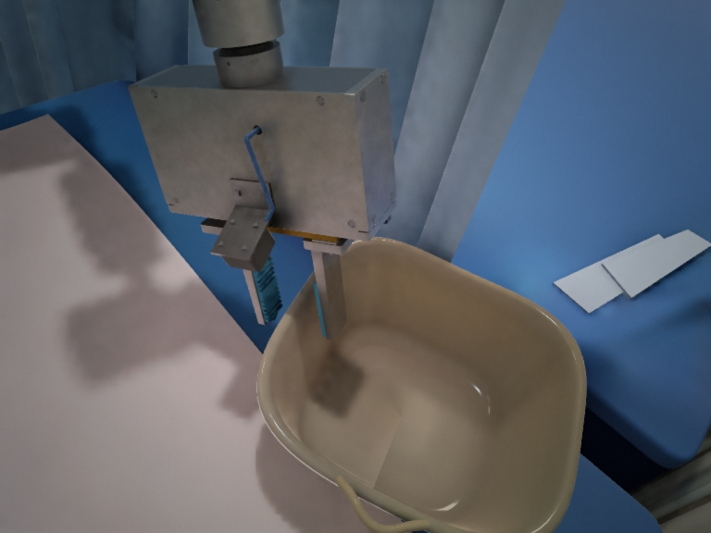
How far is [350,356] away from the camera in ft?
1.511

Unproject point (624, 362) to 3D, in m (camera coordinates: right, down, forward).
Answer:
(0.252, 0.090, 0.516)

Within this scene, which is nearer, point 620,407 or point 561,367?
point 561,367

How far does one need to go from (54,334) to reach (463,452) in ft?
1.078

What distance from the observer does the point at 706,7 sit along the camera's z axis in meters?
1.206

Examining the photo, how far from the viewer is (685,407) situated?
19.53 inches

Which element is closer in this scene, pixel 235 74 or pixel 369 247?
pixel 235 74

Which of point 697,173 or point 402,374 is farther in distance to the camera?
point 697,173

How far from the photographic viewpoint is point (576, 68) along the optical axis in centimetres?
88.8

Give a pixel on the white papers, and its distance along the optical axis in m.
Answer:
(617,268), 0.590 m

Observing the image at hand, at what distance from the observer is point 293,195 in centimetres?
30.9

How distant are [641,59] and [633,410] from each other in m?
0.729

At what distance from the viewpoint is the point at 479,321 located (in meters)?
0.452

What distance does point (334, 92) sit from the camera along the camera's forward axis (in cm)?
26.4

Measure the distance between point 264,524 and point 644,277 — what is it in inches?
18.16

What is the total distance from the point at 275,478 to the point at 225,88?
26.3 centimetres

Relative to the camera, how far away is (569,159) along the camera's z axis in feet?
2.349

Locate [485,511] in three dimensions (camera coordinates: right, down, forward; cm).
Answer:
(8.9, 16.7, 37.5)
